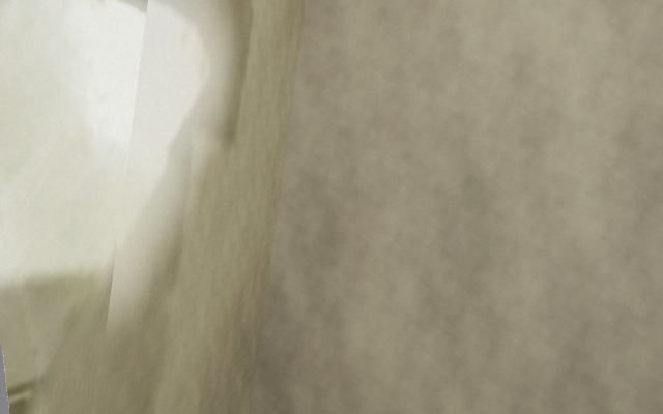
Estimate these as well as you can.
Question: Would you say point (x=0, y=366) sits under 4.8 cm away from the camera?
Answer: No

